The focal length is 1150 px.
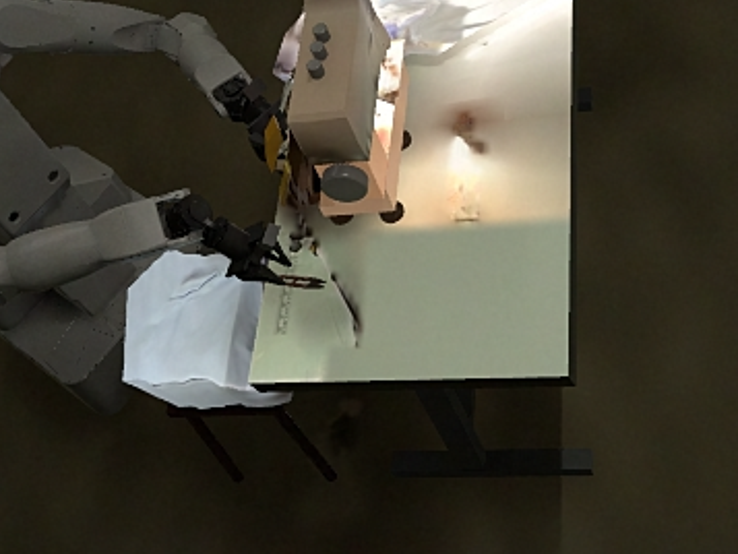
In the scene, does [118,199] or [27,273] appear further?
[118,199]

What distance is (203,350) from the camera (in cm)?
229.4

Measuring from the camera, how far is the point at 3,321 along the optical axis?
2.877 metres

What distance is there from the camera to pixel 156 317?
2355 mm

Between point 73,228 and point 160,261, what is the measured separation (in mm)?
437

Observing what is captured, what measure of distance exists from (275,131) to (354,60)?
182mm

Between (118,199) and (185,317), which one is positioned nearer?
(185,317)

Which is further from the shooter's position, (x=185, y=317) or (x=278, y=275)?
(x=185, y=317)

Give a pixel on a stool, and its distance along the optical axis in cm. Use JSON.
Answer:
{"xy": [199, 424], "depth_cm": 255.1}

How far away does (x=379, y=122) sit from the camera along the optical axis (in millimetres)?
2157

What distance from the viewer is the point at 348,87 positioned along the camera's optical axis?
6.242 feet

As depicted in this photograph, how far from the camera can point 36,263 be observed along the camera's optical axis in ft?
6.526

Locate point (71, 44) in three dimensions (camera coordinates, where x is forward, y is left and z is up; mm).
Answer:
(2443, 631, 493)

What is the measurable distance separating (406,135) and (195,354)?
1.981 feet

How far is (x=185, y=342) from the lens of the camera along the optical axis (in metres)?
2.313

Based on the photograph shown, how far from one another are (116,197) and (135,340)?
2.418ft

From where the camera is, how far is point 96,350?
280.5 centimetres

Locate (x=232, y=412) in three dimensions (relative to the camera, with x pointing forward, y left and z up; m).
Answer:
(2.431, 0.288, -0.286)

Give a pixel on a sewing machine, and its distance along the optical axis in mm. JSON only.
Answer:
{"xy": [350, 151], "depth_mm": 1958}
